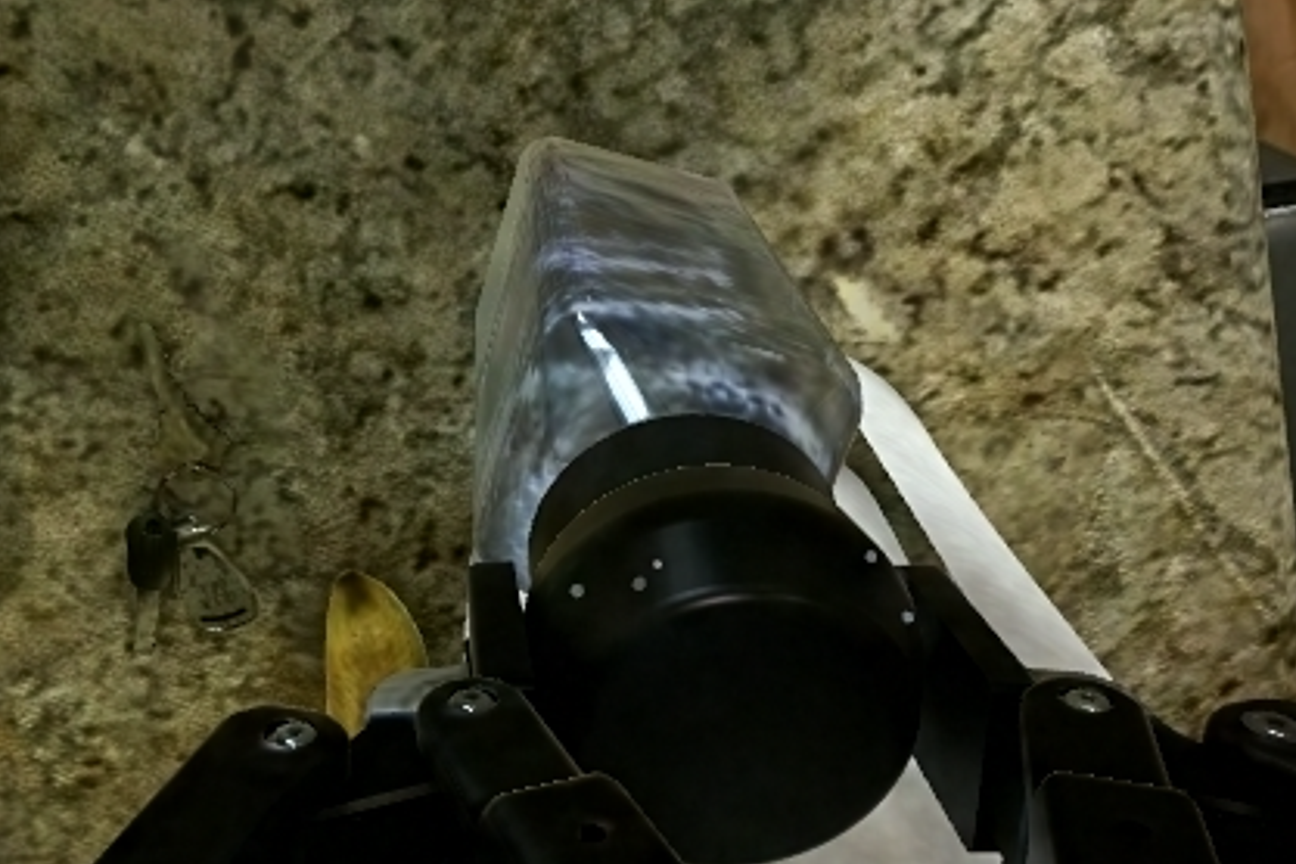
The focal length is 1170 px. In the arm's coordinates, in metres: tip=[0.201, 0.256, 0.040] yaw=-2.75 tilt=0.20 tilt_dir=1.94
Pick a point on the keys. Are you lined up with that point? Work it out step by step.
Keys: at (206, 601)
Going straight down, the gripper lands at: (629, 381)
Gap right in the picture ≈ -0.125 m
Gap up in the picture ≈ -0.135 m
Picture right, in the arm's axes = (cos(yaw), sin(yaw)) = (cos(-2.75), sin(-2.75)) = (-0.924, -0.382)
Picture up, in the arm's axes = (-sin(yaw), cos(yaw)) = (0.382, -0.924)
Move = gap right · picture right + gap up · picture up = -0.125 · (-0.924, -0.382) + (-0.135) · (0.382, -0.924) = (0.064, 0.172) m
New position = tip + move = (0.201, 0.256) + (0.064, 0.172) = (0.265, 0.428) m
Distance to move = √(0.064² + 0.172²) = 0.184 m
Lined up (within 0.02 m)? 0.184 ≥ 0.02, so no
